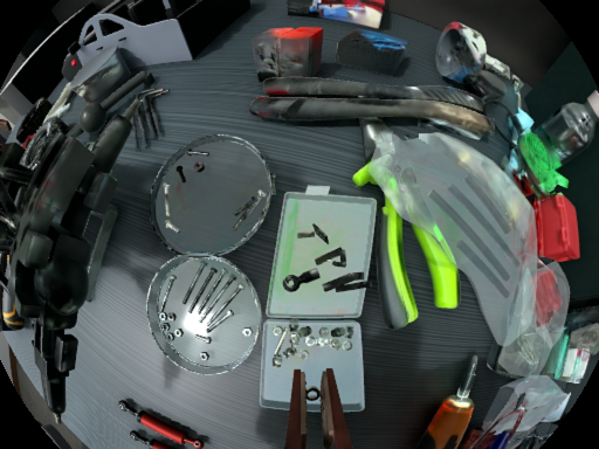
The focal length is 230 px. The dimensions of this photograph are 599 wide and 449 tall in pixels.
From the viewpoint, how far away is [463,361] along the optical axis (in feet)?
0.36

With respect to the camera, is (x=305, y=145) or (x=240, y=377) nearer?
(x=240, y=377)

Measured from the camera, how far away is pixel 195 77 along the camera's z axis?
0.601ft

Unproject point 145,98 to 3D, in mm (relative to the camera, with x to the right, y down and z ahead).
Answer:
(-158, -130, 170)

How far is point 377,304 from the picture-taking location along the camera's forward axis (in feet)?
0.41

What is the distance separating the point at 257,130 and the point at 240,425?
8.23 inches

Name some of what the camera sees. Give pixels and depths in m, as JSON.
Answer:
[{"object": "translucent plastic bags", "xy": [421, 182], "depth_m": 0.113}, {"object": "orange electric screwdriver", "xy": [452, 407], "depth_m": 0.087}, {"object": "red shock absorber", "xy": [167, 427], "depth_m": 0.090}, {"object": "shallow round dish", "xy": [225, 360], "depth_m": 0.113}, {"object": "rc crawler chassis", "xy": [56, 181], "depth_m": 0.045}, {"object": "red plastic case", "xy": [552, 248], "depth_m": 0.099}]

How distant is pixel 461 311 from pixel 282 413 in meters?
0.14

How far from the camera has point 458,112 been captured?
0.14m

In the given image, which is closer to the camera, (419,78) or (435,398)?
(435,398)

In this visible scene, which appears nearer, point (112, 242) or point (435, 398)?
point (435, 398)

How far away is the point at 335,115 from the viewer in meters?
0.14

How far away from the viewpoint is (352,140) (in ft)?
0.52

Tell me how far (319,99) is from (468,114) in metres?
0.13

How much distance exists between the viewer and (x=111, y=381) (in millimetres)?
103

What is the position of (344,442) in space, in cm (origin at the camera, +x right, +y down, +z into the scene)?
(1.8, 8.6, 5.9)

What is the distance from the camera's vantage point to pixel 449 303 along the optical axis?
0.359ft

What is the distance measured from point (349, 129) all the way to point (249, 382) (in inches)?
7.42
